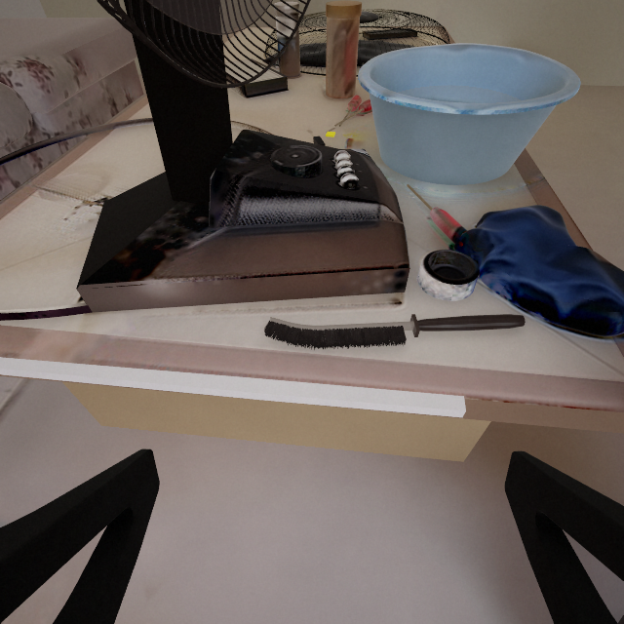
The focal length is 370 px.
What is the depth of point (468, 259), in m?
0.36
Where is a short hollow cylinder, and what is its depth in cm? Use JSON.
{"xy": [460, 281], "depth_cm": 34.2}
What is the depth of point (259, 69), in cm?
84.1
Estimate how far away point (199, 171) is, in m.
0.39
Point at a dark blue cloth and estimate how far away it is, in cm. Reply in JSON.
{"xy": [523, 260], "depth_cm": 34.6}
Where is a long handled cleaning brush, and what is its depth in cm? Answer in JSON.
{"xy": [376, 331], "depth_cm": 31.8}
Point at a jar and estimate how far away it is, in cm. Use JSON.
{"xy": [337, 88], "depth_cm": 75.4}
